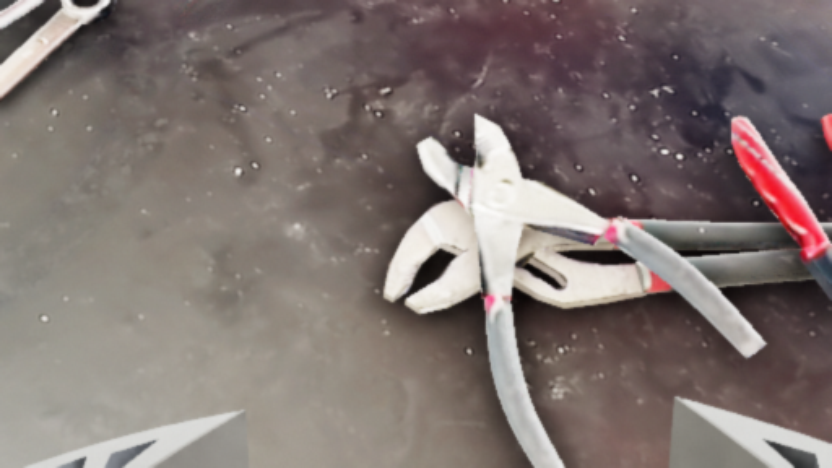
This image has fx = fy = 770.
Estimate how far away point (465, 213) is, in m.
0.336
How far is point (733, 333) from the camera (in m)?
0.299
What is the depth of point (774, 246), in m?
0.337
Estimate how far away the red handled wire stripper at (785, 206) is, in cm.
35.0
